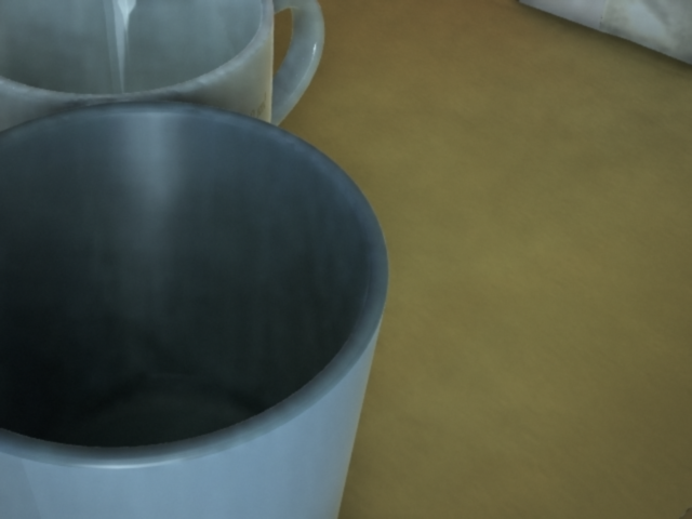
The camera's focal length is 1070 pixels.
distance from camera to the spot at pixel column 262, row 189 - 220 millimetres
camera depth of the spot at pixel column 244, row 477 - 167 millimetres
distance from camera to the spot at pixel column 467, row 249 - 320 millimetres
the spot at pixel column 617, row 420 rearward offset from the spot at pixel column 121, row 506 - 114 millimetres
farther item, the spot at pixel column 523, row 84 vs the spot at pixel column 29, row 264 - the spot at pixel column 523, row 84
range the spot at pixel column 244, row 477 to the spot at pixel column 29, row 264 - 83 millimetres
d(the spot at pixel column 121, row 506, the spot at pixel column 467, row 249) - 177 millimetres
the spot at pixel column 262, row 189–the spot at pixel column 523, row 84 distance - 189 millimetres
